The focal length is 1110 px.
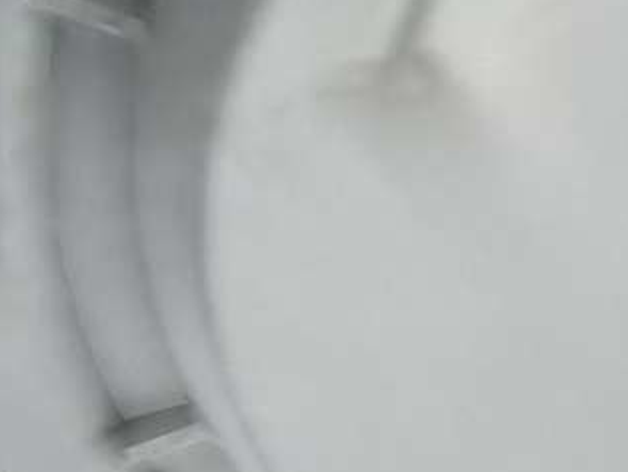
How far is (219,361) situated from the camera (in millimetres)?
160

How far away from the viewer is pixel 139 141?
0.17 m

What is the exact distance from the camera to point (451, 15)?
0.14 metres

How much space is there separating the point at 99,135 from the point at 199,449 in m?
0.06

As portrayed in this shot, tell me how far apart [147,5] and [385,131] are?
0.05 m

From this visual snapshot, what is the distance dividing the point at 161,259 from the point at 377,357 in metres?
0.04

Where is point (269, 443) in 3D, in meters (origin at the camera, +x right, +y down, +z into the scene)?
(-0.006, 0.029, 0.162)

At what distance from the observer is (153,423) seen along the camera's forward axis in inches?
7.71

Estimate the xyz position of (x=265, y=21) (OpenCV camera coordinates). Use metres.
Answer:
(-0.006, -0.027, 0.140)

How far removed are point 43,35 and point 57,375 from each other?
0.06 metres

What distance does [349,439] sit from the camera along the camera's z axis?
6.25 inches

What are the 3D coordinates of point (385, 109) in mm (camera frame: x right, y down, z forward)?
(9, -16, 141)

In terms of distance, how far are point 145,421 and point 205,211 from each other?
0.06 meters

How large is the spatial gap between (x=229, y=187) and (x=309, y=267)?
1.5 cm

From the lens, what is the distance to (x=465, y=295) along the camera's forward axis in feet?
0.48

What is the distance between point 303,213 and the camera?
0.485 feet

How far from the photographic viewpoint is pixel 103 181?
18.3cm

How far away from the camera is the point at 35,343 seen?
191 millimetres
